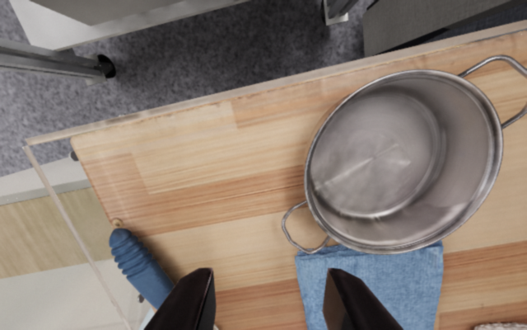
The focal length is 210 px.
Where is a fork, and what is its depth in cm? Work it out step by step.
Pixel: (133, 259)
Opposite edges: (126, 277), (152, 254)
Size in the image = √((152 - 126)² + (277 - 254)²) = 35 px
Physical size ≈ 2.4 cm
Distance from the camera = focal length × physical size / size in the image = 210 × 2.4 / 35 = 14.4 cm
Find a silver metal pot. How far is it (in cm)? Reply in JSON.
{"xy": [367, 191], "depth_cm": 14.0}
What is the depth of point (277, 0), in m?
0.554
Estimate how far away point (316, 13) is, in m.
0.563
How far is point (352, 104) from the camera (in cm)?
12.3
